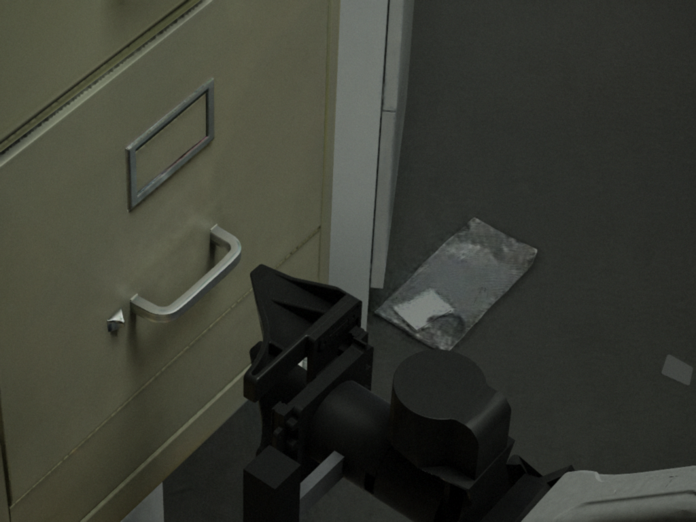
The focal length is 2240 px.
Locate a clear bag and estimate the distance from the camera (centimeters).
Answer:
(442, 315), 307.7 centimeters

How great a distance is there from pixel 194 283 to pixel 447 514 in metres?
0.296

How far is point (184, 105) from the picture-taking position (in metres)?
1.464

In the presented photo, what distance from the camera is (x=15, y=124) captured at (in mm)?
1316

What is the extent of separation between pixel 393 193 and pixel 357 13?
44.3 cm

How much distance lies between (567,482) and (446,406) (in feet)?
0.291

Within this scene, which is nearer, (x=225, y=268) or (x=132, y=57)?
(x=132, y=57)

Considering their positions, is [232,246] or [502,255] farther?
[502,255]

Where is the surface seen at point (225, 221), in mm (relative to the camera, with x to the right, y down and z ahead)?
(-87, -28, 1592)

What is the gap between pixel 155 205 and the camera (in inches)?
58.93

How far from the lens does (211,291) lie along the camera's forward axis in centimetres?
162.3

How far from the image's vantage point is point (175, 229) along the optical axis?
1.536m

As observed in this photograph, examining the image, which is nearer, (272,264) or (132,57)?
(132,57)

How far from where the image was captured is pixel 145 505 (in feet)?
6.932

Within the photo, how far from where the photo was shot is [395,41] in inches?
104.55

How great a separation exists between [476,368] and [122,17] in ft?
0.994

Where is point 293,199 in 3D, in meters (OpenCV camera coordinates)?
(-0.040, -0.046, 1.666)

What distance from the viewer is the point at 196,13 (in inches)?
56.17
